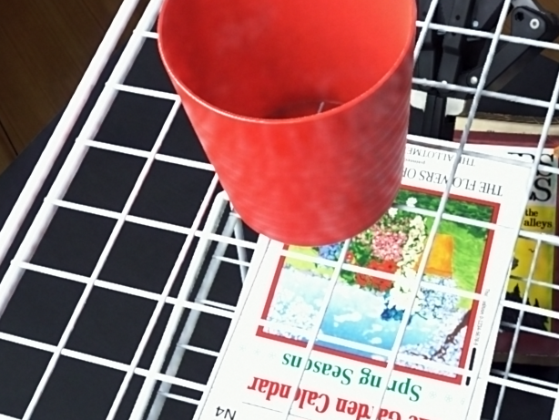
which farther the red plastic cup at [308, 41] vs the point at [460, 84] = point at [460, 84]
true distance the red plastic cup at [308, 41] to the point at [254, 224] (meters) = 0.066
depth at the point at [167, 413] (meters) = 0.759
